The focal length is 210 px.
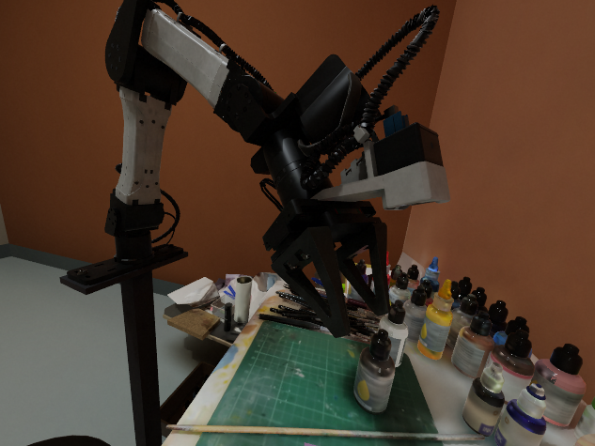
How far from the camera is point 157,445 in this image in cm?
58.2

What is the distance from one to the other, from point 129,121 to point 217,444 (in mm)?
457

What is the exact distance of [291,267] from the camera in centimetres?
17.2

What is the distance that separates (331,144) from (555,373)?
0.34 m

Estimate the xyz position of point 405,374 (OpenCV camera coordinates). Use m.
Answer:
(0.140, 0.195, 0.266)

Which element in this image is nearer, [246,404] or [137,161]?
[246,404]

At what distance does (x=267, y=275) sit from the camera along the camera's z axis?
108.5 cm

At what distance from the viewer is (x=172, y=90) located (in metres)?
0.35

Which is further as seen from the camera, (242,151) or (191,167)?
(191,167)

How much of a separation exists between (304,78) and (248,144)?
44.2 centimetres

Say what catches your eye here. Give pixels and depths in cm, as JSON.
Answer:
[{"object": "tall yellow paint bottle", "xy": [430, 337], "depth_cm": 29.2}, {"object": "grey paint bottle", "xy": [368, 376], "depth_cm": 20.9}, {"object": "long black brush", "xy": [304, 323], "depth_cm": 33.1}, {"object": "small purple ink bottle", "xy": [522, 421], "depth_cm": 18.3}, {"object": "green cutting mat", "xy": [271, 390], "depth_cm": 23.0}, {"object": "pale grey tube", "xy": [243, 296], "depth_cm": 95.6}]

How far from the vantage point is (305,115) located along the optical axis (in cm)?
20.0

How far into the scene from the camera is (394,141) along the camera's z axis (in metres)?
0.12

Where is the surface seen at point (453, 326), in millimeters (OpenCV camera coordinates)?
(240, 159, 317)

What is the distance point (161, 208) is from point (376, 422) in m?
0.49

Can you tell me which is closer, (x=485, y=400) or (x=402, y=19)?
(x=485, y=400)

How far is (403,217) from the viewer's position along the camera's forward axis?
41.68 inches

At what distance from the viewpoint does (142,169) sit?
37.6 cm
